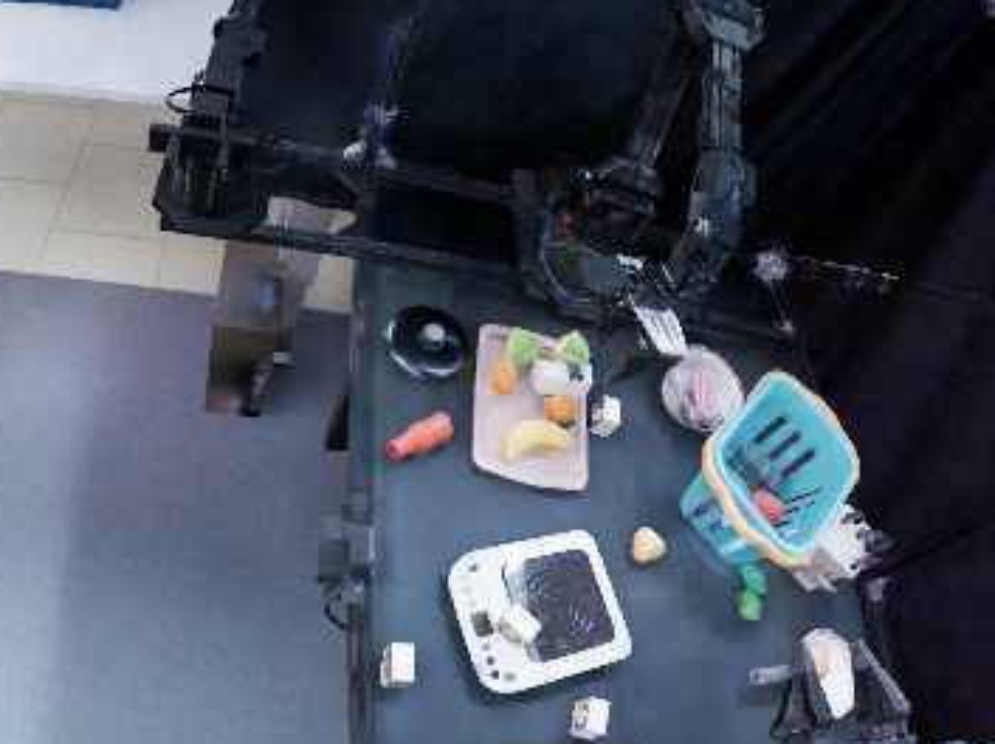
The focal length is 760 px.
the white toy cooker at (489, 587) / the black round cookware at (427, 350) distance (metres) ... 0.307
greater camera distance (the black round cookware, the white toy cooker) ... black round cookware
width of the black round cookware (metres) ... 0.115
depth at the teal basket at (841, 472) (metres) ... 0.943
